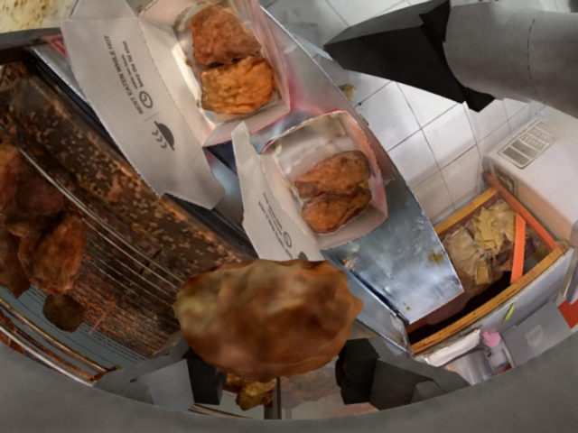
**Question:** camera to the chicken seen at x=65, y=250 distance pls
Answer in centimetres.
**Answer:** 18.0 cm.

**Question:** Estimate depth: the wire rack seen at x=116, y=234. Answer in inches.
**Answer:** 8.1 in.

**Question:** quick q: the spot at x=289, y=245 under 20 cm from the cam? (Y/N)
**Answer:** N.

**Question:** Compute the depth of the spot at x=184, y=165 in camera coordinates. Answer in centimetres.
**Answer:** 23.7 cm.

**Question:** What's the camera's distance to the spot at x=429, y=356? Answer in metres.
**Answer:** 0.899 m.

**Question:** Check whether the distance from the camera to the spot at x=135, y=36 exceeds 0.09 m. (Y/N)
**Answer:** Y.

